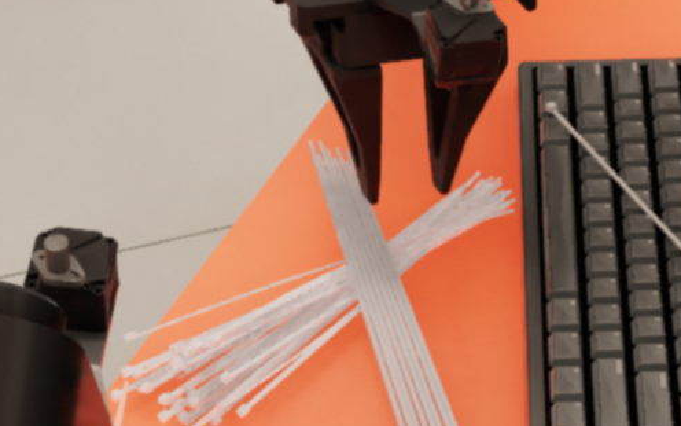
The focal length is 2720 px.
What's the difference between how far the point at (537, 345) is and how far the point at (4, 287) is from the camera (cm)? No need to be exact. Answer in JSON.
=> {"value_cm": 49}
What's the difference between how far the point at (574, 81) is and how far the point at (37, 349) is from the camera (cm)? No need to be exact. Answer in JSON.
=> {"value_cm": 66}
What's the difference between how far the point at (611, 243) is and how far the point at (426, 30) is from the camera (cm)? No need to be exact. Answer in JSON.
=> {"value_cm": 18}
Please give distance of the point at (426, 30) from the point at (537, 345). I need it in cm. No need to be exact. Answer in JSON.
=> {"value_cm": 20}
Find the depth of the point at (624, 228). I need it in cm. No need to be exact. Answer in JSON.
=> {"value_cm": 126}
What's the as-the-crow-flies distance from the point at (574, 81) to the point at (611, 243) (cm)? No need to be exact. Answer in JSON.
=> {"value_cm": 14}
